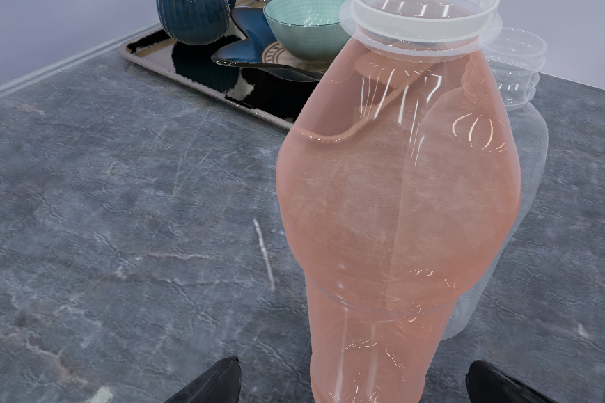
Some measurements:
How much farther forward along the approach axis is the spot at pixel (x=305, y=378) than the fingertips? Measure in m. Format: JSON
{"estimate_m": 0.058}
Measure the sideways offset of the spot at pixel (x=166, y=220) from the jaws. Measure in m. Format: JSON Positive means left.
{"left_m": 0.143}
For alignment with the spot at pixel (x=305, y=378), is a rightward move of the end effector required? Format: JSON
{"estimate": false}
